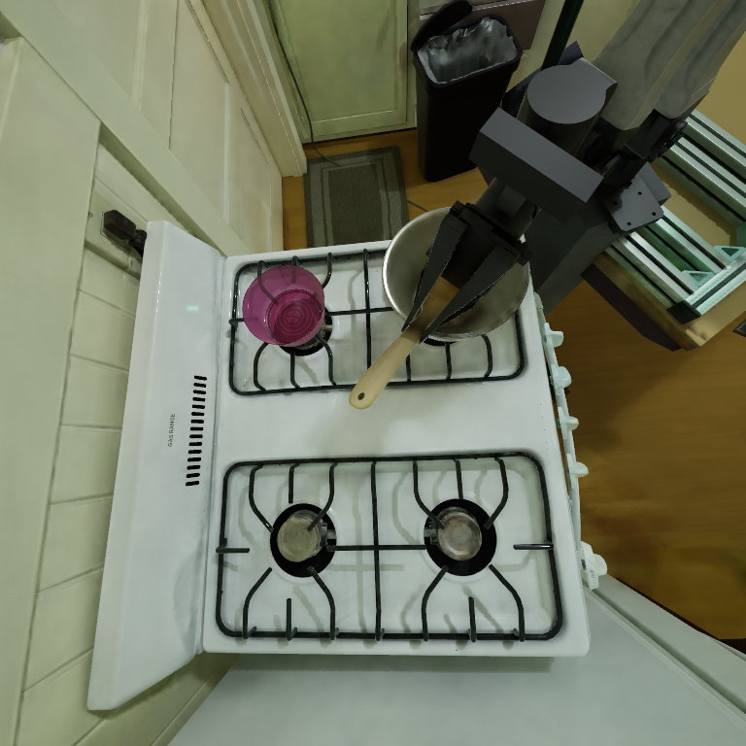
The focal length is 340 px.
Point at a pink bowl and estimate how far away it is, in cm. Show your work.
Pixel: (297, 292)
Edges: (242, 305), (324, 305)
Apparent size = 324 - 242 = 82 px
Physical size: about 11.8 cm
Distance from the camera = focal length * physical size / apparent size = 340 * 11.8 / 82 = 48.9 cm
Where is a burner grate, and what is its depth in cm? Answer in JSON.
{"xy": [335, 387], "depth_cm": 51.5}
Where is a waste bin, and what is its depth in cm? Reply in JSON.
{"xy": [480, 49], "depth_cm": 126.0}
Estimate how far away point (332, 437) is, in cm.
50.1
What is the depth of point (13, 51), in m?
0.349
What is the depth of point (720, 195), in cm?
62.3
